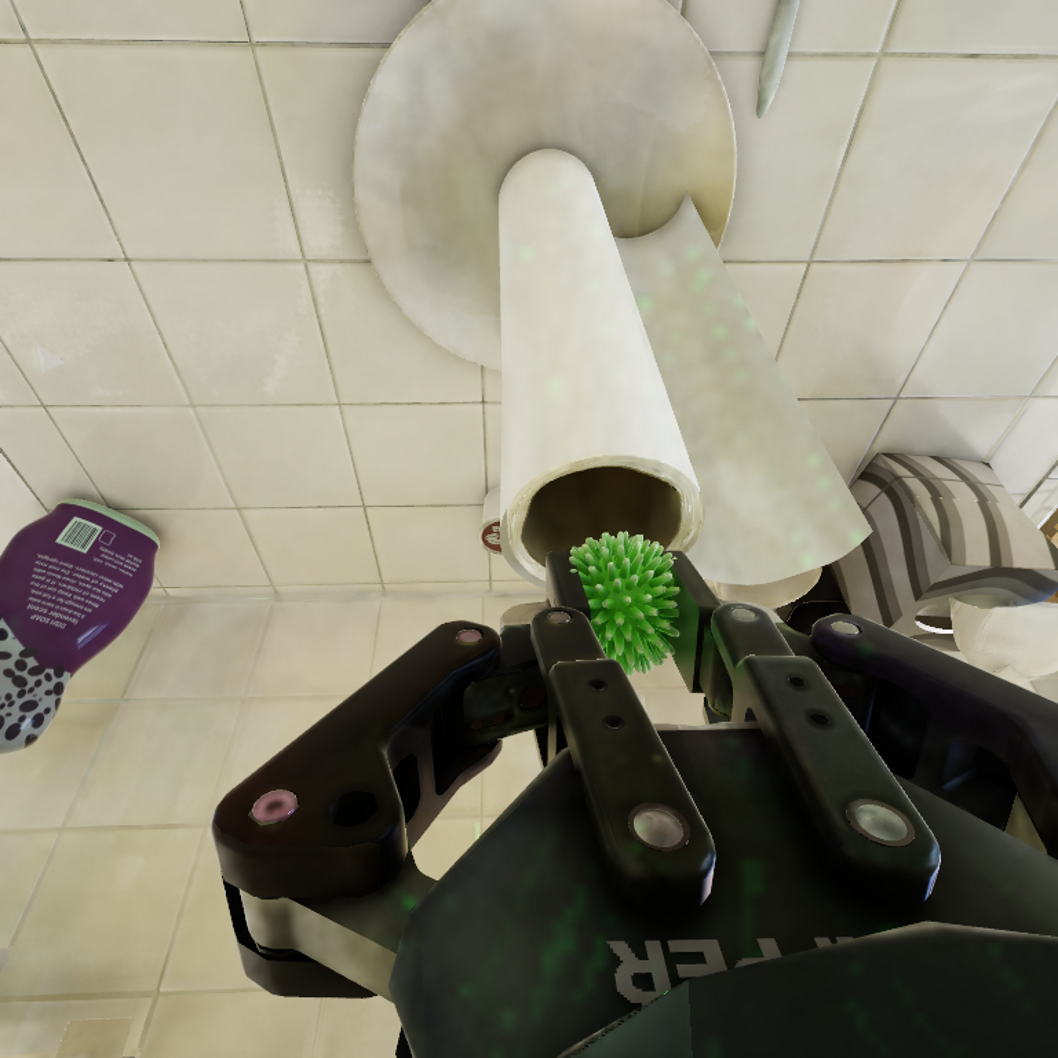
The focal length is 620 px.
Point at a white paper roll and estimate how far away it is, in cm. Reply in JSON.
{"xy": [635, 324], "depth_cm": 22.8}
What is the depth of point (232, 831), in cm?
7.4
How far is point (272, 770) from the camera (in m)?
0.084
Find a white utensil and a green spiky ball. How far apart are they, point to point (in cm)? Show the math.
White utensil: pixel (777, 40), depth ≈ 32.6 cm
Green spiky ball: pixel (627, 628), depth ≈ 14.7 cm
Difference in the image plane ≈ 30.0 cm
Depth difference = 32.6 - 14.7 = 17.9 cm
Straight-line distance = √(difference in the image plane² + depth difference²) = √(30.0² + 17.9²) = 34.9 cm
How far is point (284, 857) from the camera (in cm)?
7.3
